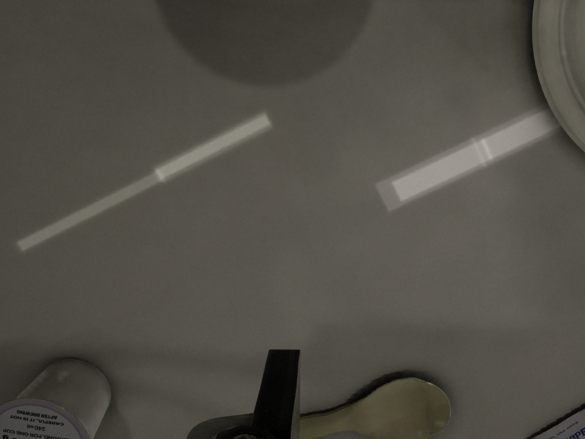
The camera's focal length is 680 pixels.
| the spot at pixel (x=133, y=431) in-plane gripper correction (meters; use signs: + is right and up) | [-0.14, -0.11] |
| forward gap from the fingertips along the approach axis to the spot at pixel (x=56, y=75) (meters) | 0.16 |
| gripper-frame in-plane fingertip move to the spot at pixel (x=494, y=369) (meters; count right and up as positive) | [+0.05, -0.08] |
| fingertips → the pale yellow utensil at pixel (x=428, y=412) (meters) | 0.19 |
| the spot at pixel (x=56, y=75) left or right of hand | left |
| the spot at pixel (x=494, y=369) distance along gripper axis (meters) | 0.17 |
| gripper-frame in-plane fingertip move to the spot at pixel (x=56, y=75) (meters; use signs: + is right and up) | [-0.15, +0.07] |
